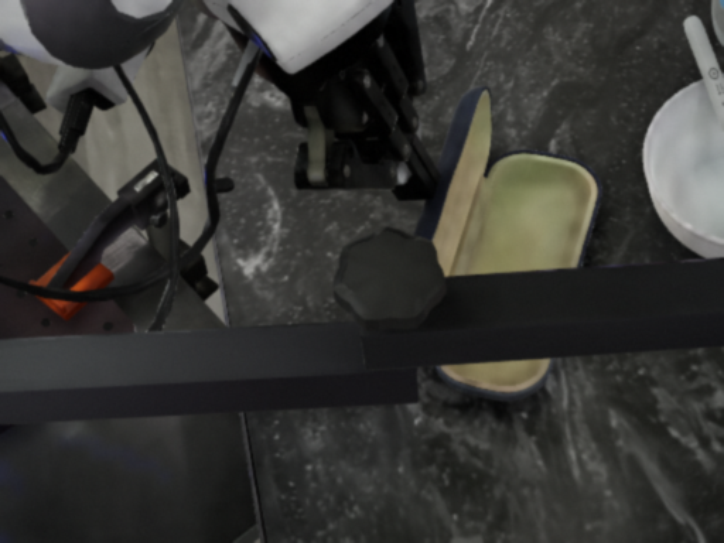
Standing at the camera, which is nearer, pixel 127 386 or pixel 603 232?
pixel 127 386

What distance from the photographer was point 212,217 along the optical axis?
3.284 feet

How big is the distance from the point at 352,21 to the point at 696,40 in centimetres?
31.1

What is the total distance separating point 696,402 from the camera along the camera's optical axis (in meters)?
1.136

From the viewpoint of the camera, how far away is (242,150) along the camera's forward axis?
1245mm

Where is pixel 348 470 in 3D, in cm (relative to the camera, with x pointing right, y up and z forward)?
(-0.7, -10.3, 112.8)

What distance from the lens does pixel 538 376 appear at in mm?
1132

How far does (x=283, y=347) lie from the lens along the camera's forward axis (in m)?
0.673

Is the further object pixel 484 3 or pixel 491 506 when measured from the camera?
pixel 484 3

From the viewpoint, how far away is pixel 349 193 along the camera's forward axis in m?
1.224

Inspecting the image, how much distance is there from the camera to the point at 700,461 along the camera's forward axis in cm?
111.7

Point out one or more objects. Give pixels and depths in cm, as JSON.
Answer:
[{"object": "marker", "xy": [717, 82], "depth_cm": 117.6}]

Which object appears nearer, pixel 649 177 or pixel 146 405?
pixel 146 405

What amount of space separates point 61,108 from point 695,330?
444mm

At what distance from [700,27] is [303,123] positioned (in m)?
0.264

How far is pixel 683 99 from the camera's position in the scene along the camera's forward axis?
118.6 cm

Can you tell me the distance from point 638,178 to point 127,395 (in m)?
0.595

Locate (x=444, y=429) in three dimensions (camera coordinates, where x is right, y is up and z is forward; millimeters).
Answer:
(43, -82, 1138)
